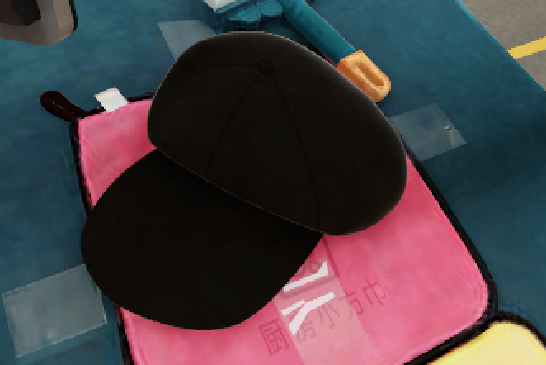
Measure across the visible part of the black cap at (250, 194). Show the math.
Actual span: about 22.0 cm
Edges: (179, 327), (324, 60)
Span in pixels = sqrt((324 - 179)^2 + (327 - 60)^2) = 304 px
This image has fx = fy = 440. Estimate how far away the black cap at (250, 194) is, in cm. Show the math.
Distance from the camera = focal length * actual span / span in pixels = 440 * 22.0 / 304 = 31.8 cm
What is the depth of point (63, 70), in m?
0.410
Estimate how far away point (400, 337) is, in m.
0.327
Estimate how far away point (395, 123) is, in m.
0.433
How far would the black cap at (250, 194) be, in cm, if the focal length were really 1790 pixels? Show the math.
Distance from the camera = focal length * actual span / span in pixels = 1790 * 22.0 / 304 = 129.5 cm
